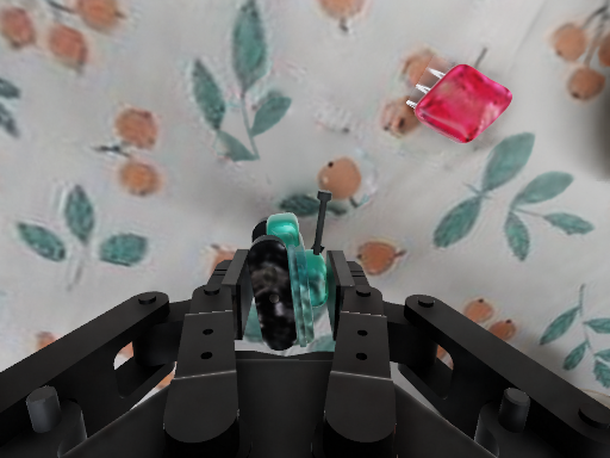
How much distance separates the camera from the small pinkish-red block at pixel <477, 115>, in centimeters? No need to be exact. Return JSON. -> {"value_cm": 20}
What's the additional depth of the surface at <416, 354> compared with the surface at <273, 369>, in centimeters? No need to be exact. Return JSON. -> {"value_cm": 3}
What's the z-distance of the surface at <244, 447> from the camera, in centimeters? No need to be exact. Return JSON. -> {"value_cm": 6}
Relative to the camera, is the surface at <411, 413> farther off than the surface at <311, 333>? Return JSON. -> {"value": false}
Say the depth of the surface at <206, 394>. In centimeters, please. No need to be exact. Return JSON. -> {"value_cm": 6}
